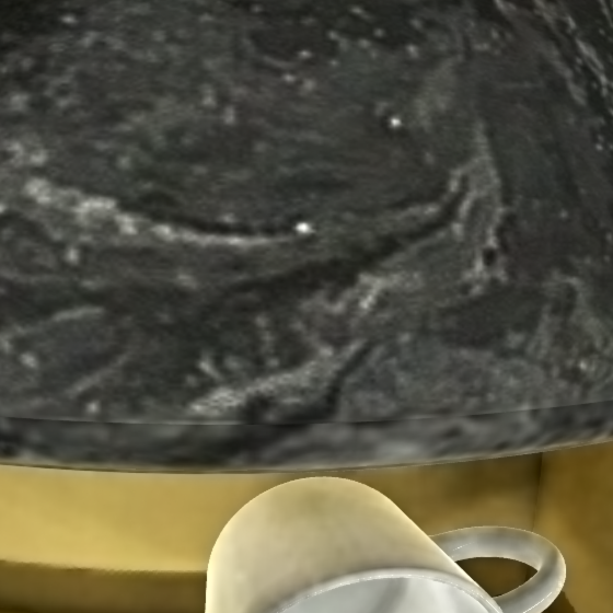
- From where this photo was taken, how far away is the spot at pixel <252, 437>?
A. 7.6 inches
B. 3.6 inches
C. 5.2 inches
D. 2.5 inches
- B
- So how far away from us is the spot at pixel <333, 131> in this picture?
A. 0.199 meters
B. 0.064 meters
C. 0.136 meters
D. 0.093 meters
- D
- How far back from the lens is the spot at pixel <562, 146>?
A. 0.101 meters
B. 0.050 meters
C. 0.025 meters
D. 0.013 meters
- A
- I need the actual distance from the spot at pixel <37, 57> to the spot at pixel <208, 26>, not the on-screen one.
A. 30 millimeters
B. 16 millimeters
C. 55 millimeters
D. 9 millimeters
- A
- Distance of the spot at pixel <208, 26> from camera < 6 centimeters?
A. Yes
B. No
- B
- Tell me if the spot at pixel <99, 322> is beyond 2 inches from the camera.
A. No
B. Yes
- B
